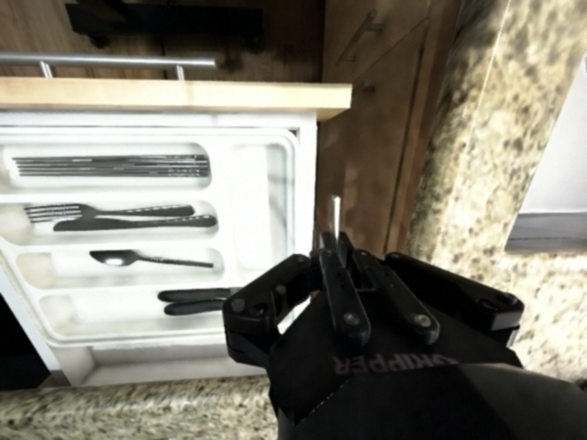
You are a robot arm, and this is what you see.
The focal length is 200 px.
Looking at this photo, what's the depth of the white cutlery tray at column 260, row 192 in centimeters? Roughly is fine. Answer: About 28 centimeters.
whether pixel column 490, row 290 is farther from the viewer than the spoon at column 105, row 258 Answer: No.
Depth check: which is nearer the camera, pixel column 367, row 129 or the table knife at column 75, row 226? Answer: The table knife at column 75, row 226.
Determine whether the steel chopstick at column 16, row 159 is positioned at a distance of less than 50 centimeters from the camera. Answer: Yes.
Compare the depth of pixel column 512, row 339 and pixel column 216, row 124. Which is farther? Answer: Pixel column 216, row 124.
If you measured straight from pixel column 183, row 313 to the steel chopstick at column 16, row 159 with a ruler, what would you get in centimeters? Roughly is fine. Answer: About 29 centimeters.
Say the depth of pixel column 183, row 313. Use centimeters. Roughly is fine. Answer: About 32 centimeters.
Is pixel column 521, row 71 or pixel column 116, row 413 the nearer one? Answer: Pixel column 521, row 71.
